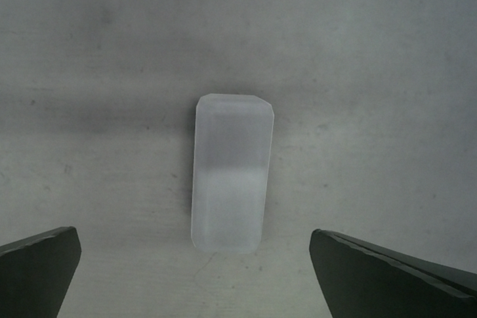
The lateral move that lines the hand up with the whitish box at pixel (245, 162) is 2.6 cm right.
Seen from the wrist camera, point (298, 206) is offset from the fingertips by 6.7 cm right.
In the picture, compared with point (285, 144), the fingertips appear lower.
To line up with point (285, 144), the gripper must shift right.
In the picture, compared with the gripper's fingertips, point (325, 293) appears lower.
